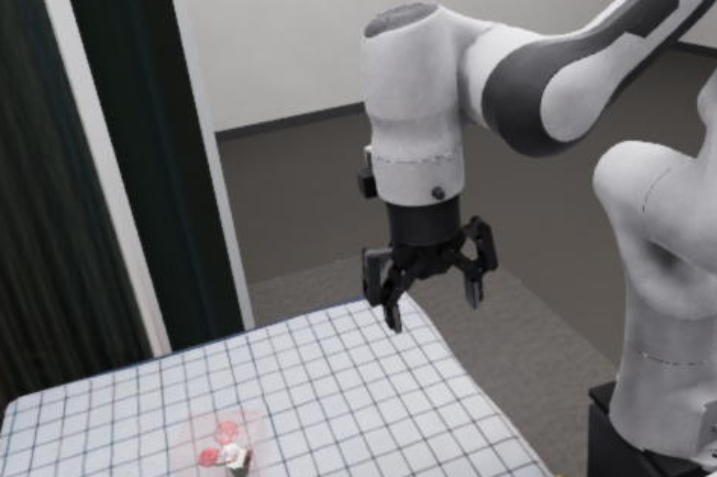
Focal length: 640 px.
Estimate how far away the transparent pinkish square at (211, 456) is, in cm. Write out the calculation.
Real span ≈ 14.5 cm
Endpoints: (168, 459), (271, 454)
Apparent span = sqrt((271 - 168)^2 + (459 - 454)^2) = 103 px
Distance from the camera = focal length * real span / apparent span = 640 * 14.5 / 103 = 90.1 cm
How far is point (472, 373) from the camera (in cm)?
203.4
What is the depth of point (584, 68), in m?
0.508
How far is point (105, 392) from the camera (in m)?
1.082
